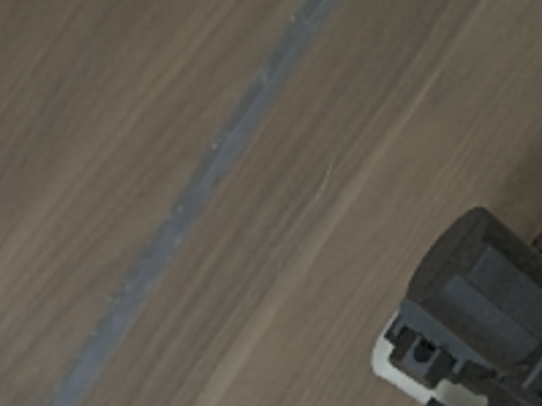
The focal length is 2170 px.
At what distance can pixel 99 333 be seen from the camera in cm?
134.8

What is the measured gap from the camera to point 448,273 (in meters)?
1.015

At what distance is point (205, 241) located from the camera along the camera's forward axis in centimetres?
135.4

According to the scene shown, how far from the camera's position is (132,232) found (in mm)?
1365

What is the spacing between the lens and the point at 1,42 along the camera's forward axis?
1.426m

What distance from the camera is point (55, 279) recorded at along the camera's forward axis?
4.481 feet

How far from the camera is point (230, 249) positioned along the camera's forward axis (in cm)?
134.9

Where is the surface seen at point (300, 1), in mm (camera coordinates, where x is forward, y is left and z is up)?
(1393, -19, 129)

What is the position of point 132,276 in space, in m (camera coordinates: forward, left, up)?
(1.356, 0.087, -0.046)

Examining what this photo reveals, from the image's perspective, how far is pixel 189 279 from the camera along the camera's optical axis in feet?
4.422

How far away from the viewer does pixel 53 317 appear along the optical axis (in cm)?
135.8
